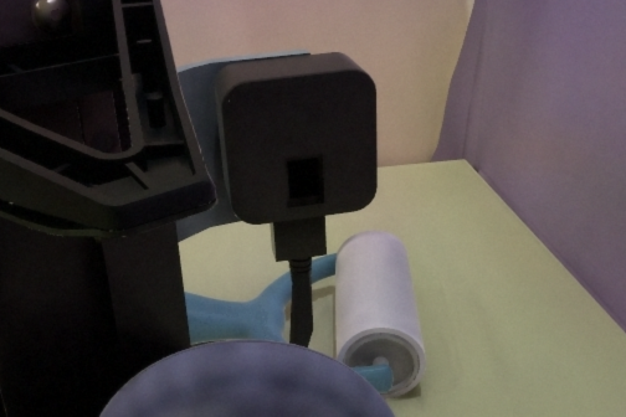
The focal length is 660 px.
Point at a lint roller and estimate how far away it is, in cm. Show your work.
Location: (369, 289)
Opposite edges: (335, 322), (417, 307)
Size in pixels = sqrt((417 - 335)**2 + (322 - 307)**2) = 83 px
Actual size ~ 4.5 cm
Depth = focal length * actual size / size in pixels = 660 * 4.5 / 83 = 35.8 cm
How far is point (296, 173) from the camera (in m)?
0.207
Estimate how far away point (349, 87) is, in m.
0.174
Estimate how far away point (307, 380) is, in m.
0.083
